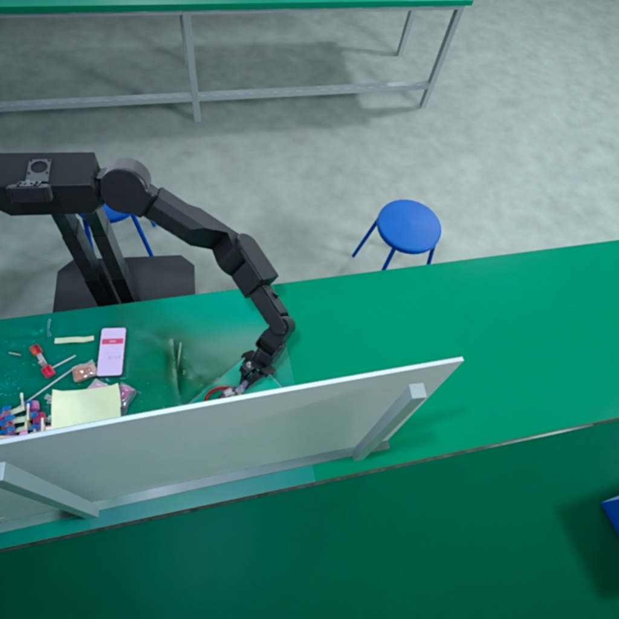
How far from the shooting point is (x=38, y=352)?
150.5cm

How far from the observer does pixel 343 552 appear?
1.36m

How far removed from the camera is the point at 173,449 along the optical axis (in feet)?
3.53

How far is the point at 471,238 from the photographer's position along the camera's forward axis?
2.91 metres

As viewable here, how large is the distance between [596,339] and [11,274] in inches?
103.82

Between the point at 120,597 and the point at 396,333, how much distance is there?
1.11 metres

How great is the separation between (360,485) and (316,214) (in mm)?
1776

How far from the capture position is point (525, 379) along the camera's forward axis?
1672mm

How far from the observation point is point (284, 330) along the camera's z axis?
55.91 inches

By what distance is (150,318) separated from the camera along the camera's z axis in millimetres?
1623

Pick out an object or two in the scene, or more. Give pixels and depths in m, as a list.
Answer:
- smartphone (114, 353): 1.542 m

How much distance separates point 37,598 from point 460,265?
1663 millimetres

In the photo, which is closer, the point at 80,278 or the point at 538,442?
the point at 538,442

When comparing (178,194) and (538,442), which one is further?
(178,194)

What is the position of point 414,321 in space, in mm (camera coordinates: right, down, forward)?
(370, 43, 1730)

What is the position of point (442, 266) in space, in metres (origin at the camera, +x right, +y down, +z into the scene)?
(0.499, -0.160, 1.856)

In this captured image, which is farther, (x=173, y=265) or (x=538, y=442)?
(x=173, y=265)

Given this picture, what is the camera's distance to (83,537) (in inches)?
51.37
